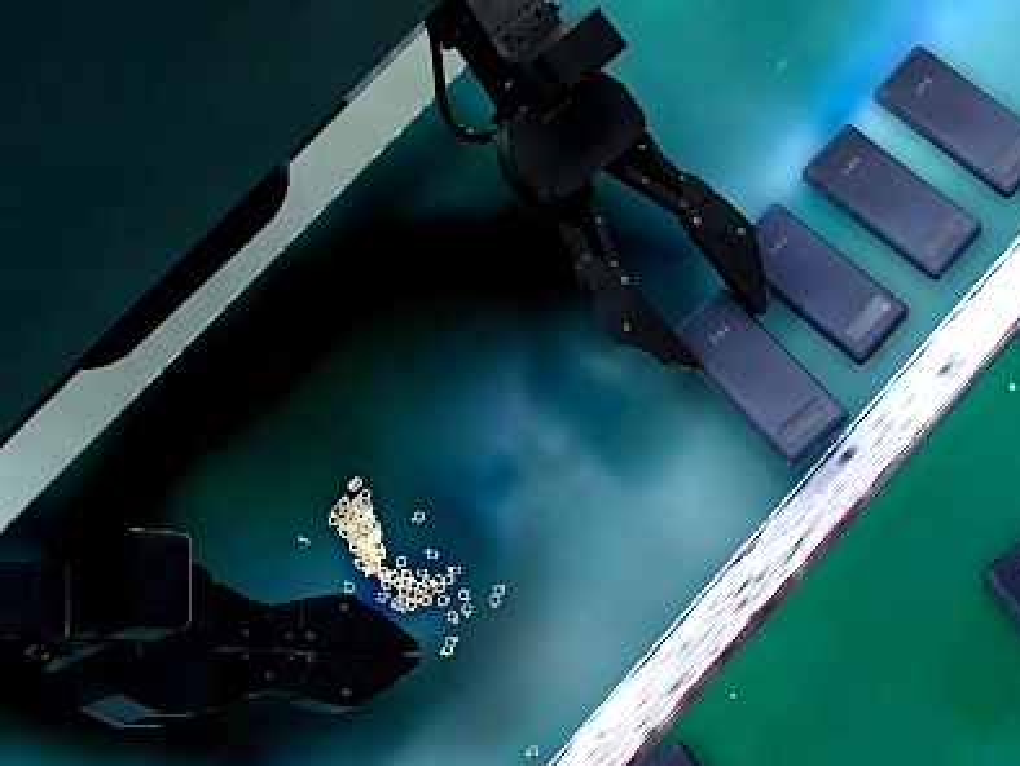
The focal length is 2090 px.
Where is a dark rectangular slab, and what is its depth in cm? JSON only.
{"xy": [788, 392], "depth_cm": 124.9}
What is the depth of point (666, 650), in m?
1.25
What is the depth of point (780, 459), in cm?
129.3
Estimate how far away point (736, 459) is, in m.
1.29
